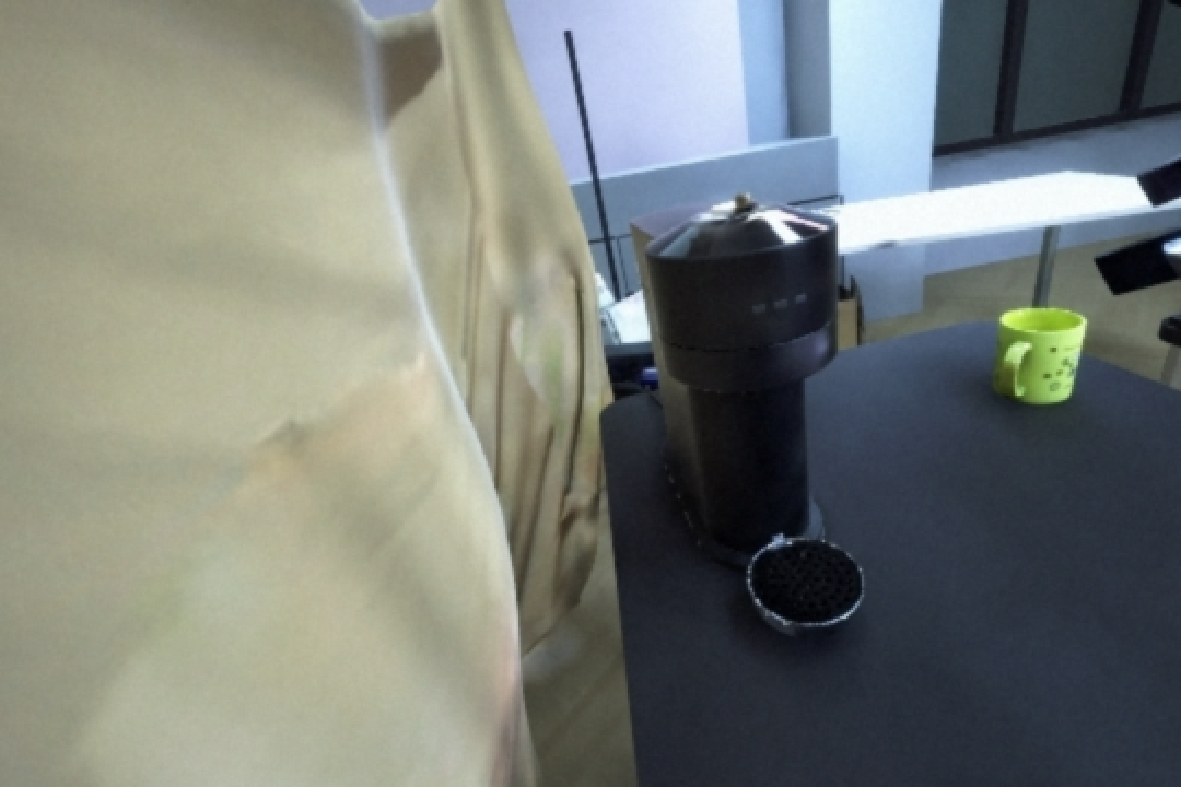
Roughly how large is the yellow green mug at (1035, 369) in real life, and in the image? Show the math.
Physical size ≈ 12.6 cm
Opposite edges: (1031, 403), (1045, 308)
Apparent size = √((1045 − 1031)² + (403 − 308)²) = 96 px
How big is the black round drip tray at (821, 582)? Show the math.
Physical size ≈ 8.7 cm
Opposite edges: (748, 580), (863, 595)
Apparent size = √((863 − 748)² + (595 − 580)²) = 116 px
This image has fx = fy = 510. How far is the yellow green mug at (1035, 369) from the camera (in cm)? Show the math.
Depth = focal length × physical size / apparent size = 510 × 12.6 / 96 = 66.9 cm
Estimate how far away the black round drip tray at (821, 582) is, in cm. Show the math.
Depth = focal length × physical size / apparent size = 510 × 8.7 / 116 = 38.2 cm
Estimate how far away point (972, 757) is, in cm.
31.4
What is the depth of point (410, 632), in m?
0.315
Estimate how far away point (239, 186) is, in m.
0.240
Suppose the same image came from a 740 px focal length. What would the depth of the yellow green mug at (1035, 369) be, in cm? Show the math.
Depth = focal length × physical size / apparent size = 740 × 12.6 / 96 = 97.1 cm
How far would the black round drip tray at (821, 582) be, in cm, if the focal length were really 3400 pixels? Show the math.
Depth = focal length × physical size / apparent size = 3400 × 8.7 / 116 = 255.0 cm
